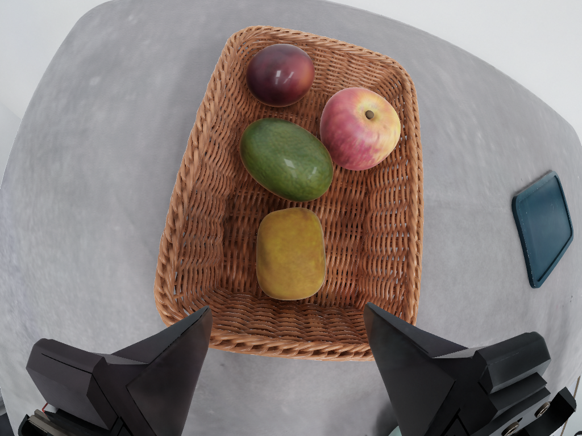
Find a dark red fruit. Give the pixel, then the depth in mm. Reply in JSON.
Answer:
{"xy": [270, 74], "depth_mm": 201}

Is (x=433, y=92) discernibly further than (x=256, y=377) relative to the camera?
Yes

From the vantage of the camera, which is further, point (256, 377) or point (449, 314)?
point (449, 314)

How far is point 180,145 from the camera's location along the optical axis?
24.3cm

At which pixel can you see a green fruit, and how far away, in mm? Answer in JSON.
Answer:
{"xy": [277, 153], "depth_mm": 187}

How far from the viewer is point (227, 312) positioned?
18.4 cm

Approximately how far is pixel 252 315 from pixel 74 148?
0.272m

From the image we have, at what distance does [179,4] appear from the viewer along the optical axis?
0.936ft

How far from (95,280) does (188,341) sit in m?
0.189

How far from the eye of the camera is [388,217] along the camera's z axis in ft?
0.726

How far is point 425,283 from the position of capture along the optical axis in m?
0.258

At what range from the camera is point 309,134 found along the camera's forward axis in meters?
0.198

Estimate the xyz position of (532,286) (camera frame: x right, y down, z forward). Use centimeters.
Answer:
(39.5, 11.2, 28.7)

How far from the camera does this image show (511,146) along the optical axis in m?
0.340

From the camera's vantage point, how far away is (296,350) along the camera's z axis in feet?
0.531

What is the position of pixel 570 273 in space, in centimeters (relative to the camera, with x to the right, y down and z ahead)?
(61.9, 12.4, 32.7)

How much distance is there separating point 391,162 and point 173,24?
1.149 feet

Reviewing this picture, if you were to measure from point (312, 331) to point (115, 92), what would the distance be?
1.102 feet

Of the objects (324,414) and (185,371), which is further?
(324,414)

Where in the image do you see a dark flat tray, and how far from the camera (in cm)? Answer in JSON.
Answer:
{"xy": [541, 202], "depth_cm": 32.7}
